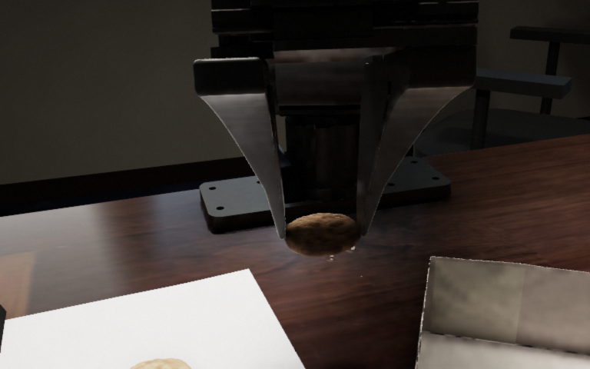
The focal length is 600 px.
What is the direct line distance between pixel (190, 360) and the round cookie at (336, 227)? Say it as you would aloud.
eleven centimetres
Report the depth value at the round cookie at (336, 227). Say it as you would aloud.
twenty-eight centimetres
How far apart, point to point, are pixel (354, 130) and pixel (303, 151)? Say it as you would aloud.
four centimetres
